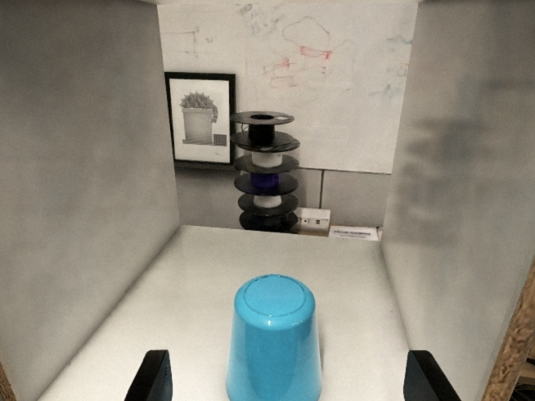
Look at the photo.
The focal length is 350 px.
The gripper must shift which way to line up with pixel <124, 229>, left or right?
left

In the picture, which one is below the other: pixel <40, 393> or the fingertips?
pixel <40, 393>

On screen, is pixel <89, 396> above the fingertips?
no

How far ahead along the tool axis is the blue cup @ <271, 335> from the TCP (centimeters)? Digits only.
7.4

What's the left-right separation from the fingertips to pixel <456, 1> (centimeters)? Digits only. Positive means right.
12.9

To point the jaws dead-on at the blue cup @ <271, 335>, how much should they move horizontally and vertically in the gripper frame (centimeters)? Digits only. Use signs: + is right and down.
(-0.5, 5.5)

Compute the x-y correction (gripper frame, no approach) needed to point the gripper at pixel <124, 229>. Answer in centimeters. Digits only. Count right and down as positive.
(-15.6, 4.3)

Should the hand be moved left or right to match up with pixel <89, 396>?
left

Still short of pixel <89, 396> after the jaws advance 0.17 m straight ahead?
no

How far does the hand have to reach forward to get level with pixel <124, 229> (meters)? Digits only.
0.225

